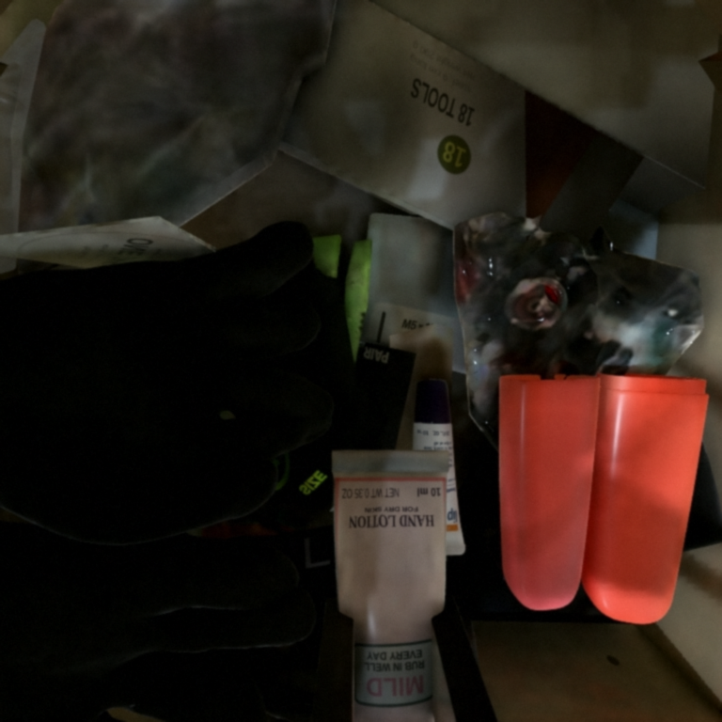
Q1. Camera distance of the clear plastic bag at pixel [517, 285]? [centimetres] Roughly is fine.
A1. 16 centimetres.

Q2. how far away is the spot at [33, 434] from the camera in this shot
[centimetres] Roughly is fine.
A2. The spot at [33, 434] sits about 9 centimetres away.

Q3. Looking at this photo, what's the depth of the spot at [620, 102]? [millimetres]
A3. That's 155 millimetres.

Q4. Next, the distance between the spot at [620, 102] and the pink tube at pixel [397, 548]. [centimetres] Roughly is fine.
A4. I get 22 centimetres.

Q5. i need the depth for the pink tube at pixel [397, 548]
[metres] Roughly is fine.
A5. The camera is 0.08 metres from the pink tube at pixel [397, 548].

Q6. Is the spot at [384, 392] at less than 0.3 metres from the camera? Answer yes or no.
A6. yes

